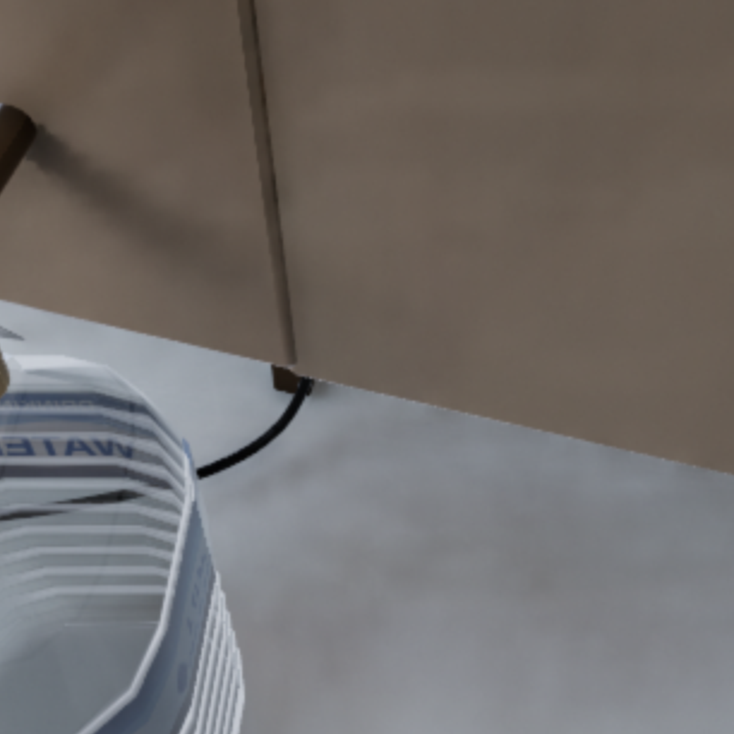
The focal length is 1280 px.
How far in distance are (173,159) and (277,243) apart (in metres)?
0.020

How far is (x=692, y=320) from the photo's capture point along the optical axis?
17.7 centimetres

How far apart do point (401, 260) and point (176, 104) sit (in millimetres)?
39

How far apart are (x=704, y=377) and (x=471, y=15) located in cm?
6.7

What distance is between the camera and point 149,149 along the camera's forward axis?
17.8cm

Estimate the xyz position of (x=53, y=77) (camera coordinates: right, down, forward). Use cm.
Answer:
(-4.3, -4.0, 17.1)

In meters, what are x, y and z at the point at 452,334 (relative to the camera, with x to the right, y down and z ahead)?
(0.013, -0.005, 0.195)

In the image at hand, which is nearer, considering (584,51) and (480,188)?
(584,51)

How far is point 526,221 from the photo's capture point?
0.171 m

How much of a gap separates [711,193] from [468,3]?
0.125 ft

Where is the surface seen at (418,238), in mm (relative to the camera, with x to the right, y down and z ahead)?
(7, -18, 179)

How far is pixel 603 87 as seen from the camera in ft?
0.489

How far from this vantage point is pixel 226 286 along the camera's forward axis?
199mm

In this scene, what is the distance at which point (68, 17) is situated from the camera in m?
0.161

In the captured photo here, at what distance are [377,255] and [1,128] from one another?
5.7 cm

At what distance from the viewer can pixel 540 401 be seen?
7.95 inches

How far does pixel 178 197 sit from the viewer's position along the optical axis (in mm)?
185

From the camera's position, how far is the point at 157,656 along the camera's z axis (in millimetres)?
438

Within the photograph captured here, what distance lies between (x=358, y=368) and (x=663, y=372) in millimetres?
48
